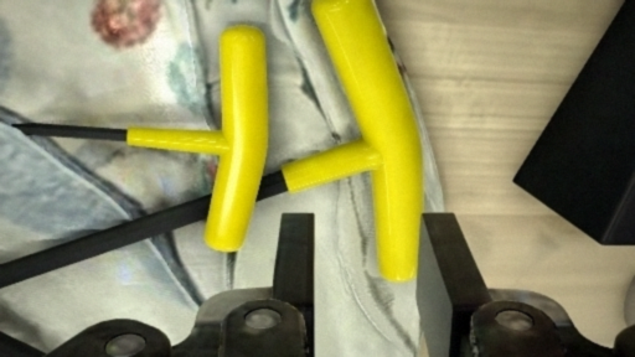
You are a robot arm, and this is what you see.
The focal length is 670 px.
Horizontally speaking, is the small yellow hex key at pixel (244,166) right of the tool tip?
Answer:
No
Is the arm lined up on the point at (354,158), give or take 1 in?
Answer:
Yes
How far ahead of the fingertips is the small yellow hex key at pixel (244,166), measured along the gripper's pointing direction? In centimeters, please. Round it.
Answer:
9 cm
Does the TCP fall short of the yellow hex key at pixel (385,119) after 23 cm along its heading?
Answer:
No
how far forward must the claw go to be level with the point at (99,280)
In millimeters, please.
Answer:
103 mm
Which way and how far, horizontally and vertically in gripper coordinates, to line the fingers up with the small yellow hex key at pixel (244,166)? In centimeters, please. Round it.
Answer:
3 cm left, 1 cm down
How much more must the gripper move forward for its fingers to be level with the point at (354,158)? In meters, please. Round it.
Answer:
0.10 m
